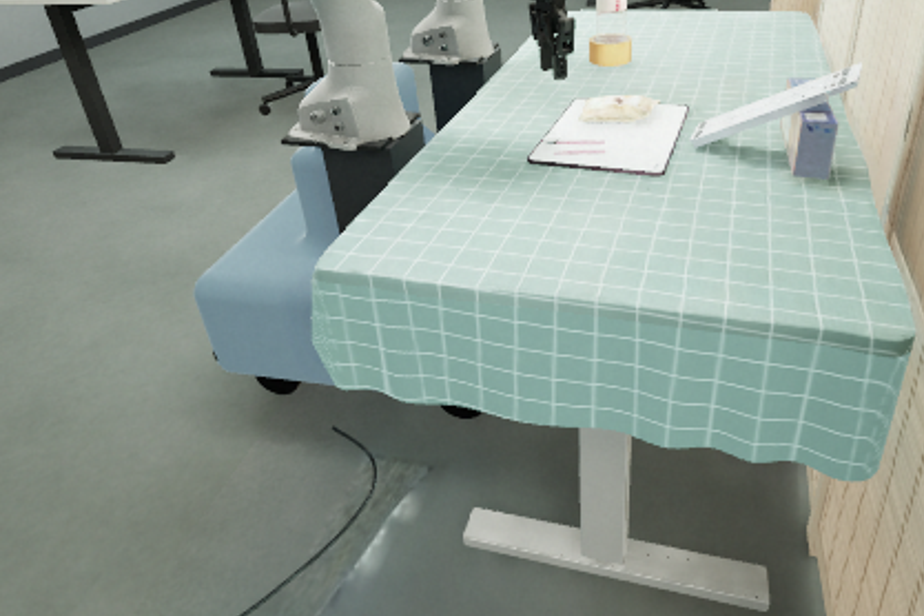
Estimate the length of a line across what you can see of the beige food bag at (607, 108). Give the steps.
Physical size: about 12.6 cm
Edge pixels: (582, 108), (653, 108)
Size in the image = 653 - 582 = 71 px
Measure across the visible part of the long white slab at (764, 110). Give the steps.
Physical size: about 26.3 cm
Edge pixels: (691, 139), (859, 75)
Size in the image = sqrt((859 - 691)^2 + (139 - 75)^2) = 180 px
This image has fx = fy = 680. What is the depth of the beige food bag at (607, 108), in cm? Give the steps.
Distance = focal length * physical size / size in the image = 680 * 12.6 / 71 = 120.7 cm
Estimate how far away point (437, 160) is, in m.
1.144
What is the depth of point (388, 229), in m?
0.951
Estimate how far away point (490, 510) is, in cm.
135.6
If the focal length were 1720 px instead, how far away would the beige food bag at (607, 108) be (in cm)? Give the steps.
Distance = focal length * physical size / size in the image = 1720 * 12.6 / 71 = 305.2 cm
